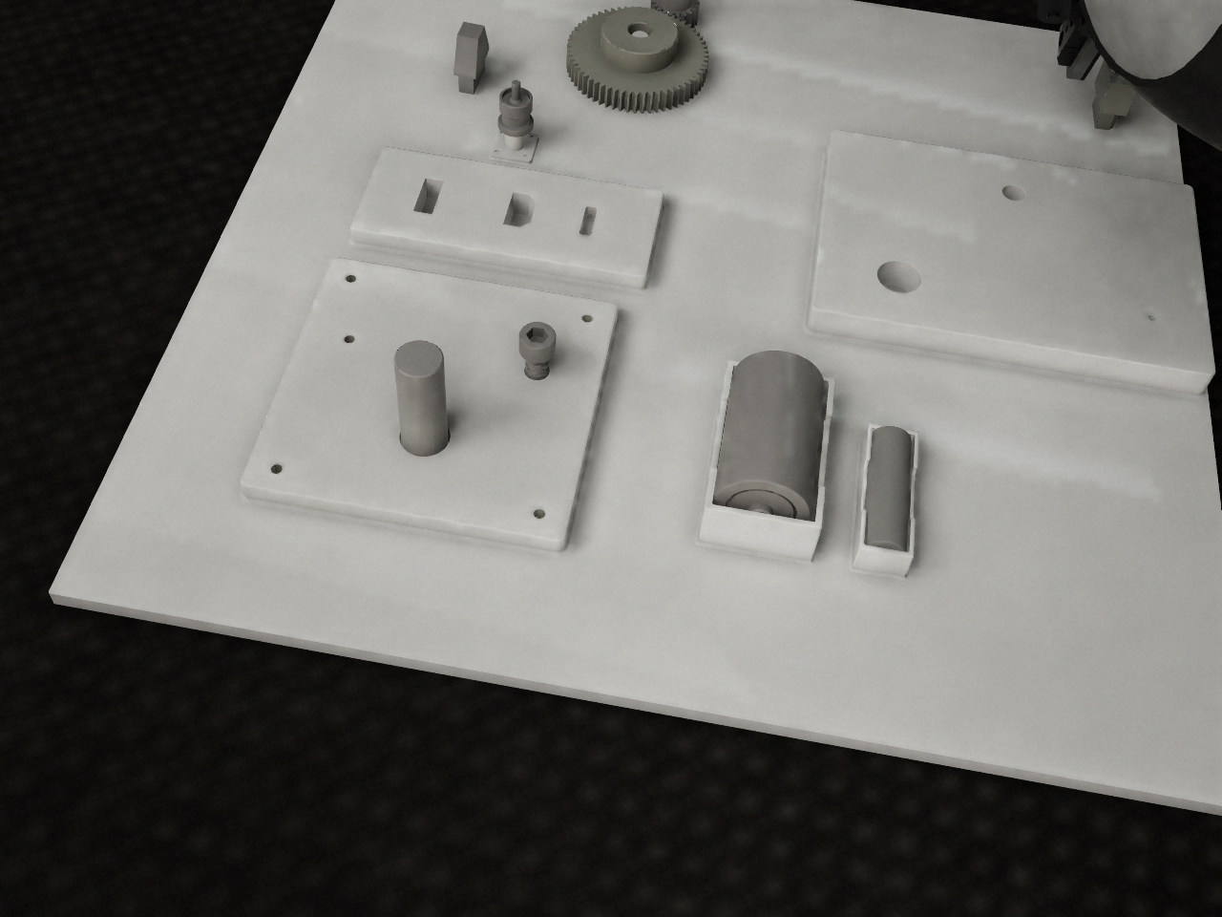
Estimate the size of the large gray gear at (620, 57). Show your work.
True size ~ 6.2 cm
Endpoints: (567, 51), (707, 68)
Apparent size = sqrt((707 - 567)**2 + (68 - 51)**2) = 141 px
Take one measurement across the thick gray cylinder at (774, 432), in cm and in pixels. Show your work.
True size ~ 3.2 cm
Endpoints: (724, 425), (819, 439)
Apparent size = sqrt((819 - 724)**2 + (439 - 425)**2) = 96 px
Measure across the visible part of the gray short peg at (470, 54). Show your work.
True size ~ 2.9 cm
Endpoints: (467, 93), (474, 23)
Apparent size = sqrt((474 - 467)**2 + (93 - 23)**2) = 70 px
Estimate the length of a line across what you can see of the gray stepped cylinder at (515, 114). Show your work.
True size ~ 2.3 cm
Endpoints: (515, 80), (515, 137)
Apparent size = 137 - 80 = 57 px
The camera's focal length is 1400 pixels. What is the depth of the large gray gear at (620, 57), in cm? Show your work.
Depth = focal length * true size / apparent size = 1400 * 6.2 / 141 = 61.6 cm
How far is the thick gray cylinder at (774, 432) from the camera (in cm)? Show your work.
Depth = focal length * true size / apparent size = 1400 * 3.2 / 96 = 46.7 cm
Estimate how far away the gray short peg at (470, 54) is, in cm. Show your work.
Depth = focal length * true size / apparent size = 1400 * 2.9 / 70 = 58.0 cm
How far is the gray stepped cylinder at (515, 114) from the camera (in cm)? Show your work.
Depth = focal length * true size / apparent size = 1400 * 2.3 / 57 = 56.5 cm
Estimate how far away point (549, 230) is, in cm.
54.8
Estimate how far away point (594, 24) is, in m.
0.625
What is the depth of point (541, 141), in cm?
59.1
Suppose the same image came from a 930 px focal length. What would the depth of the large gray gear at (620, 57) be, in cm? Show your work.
Depth = focal length * true size / apparent size = 930 * 6.2 / 141 = 40.9 cm
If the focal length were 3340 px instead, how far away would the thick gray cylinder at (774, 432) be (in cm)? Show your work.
Depth = focal length * true size / apparent size = 3340 * 3.2 / 96 = 111.3 cm
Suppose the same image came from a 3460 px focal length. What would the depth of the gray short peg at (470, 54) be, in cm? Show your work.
Depth = focal length * true size / apparent size = 3460 * 2.9 / 70 = 143.3 cm
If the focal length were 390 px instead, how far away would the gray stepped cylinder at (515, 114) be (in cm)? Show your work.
Depth = focal length * true size / apparent size = 390 * 2.3 / 57 = 15.7 cm
